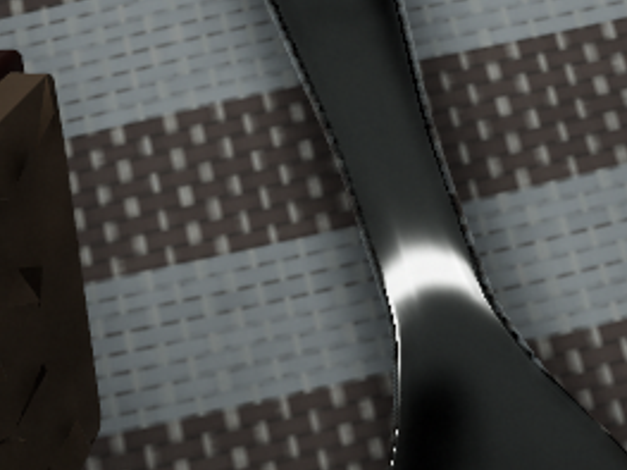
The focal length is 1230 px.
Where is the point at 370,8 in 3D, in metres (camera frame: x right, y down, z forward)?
(0.004, -0.016, 0.087)

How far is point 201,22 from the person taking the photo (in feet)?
0.313

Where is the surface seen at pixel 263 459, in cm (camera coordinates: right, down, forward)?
(-0.3, 1.5, 8.5)

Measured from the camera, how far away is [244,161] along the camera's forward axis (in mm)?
92

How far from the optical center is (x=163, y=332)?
0.088 metres

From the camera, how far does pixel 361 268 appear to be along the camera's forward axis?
0.089 m

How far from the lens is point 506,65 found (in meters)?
0.092

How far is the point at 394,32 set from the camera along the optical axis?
0.285 ft

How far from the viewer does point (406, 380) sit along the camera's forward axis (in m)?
0.079

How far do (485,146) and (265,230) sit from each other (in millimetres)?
17

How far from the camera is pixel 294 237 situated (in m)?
0.090

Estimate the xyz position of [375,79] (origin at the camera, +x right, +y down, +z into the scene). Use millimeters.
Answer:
(4, -11, 85)

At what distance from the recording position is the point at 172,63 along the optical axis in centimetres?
9.5
